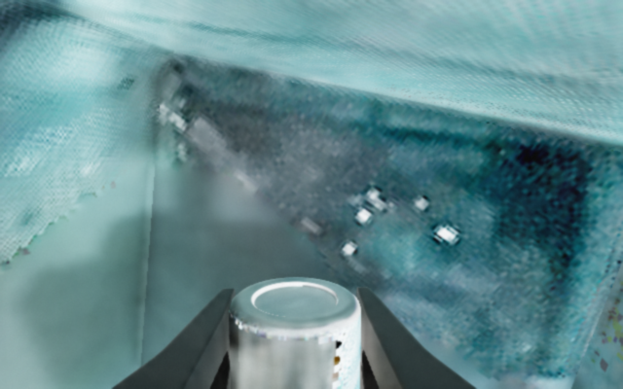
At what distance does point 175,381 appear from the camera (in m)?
0.071

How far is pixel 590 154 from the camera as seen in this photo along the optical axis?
0.434 ft

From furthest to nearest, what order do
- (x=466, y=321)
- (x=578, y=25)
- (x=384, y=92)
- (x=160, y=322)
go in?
(x=160, y=322)
(x=466, y=321)
(x=384, y=92)
(x=578, y=25)

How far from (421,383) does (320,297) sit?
42mm

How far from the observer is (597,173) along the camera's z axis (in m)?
0.133

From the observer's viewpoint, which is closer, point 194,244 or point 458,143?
point 458,143

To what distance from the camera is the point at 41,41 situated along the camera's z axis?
0.119 meters

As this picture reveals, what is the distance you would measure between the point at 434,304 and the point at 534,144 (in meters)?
0.059

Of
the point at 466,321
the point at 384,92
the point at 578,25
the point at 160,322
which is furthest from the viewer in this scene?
the point at 160,322

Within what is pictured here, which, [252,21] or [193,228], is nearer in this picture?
[252,21]

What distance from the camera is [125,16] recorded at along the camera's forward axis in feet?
0.336

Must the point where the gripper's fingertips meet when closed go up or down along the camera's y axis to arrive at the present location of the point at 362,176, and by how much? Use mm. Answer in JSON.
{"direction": "up", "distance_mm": 33}

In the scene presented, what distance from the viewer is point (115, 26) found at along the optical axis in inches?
4.89

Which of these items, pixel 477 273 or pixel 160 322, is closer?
pixel 477 273

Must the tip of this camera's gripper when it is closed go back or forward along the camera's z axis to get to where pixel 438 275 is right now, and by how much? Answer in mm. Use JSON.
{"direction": "forward", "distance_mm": 35}

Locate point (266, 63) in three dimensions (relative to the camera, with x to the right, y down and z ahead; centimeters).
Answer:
(-1.2, -3.6, 12.9)

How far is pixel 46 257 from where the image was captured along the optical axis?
0.455 feet

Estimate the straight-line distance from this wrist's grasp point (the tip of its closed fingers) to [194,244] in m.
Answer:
0.068

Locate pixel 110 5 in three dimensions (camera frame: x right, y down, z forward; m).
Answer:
(-0.039, -0.037, 0.093)

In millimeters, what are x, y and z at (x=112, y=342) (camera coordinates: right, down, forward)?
(-74, 55, 176)

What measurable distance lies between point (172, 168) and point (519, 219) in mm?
115

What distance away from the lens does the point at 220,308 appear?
9.9cm

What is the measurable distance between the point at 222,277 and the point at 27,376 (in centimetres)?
6.6

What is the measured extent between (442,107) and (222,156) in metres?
0.073

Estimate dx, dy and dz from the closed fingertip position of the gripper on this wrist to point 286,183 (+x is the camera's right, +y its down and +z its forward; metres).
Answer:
(-0.004, -0.031, 0.040)

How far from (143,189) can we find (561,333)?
14.6cm

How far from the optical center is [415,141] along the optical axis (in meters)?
0.143
